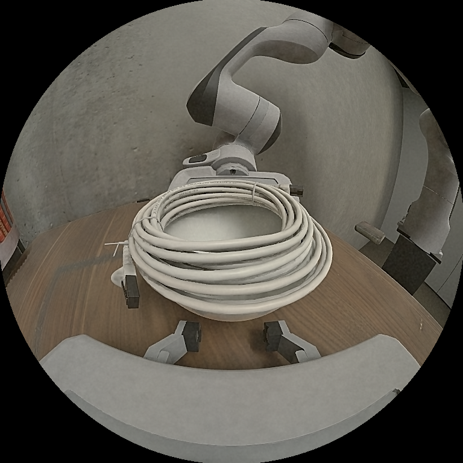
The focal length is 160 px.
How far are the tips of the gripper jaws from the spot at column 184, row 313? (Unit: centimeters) 5.4 cm
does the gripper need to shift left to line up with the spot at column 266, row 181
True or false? False
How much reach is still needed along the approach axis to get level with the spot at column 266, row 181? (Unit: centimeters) 15.8 cm
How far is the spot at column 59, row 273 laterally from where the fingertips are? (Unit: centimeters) 28.0 cm left
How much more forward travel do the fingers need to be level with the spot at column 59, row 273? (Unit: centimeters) 4.2 cm
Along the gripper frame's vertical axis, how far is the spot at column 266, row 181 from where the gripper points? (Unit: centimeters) 12.8 cm up
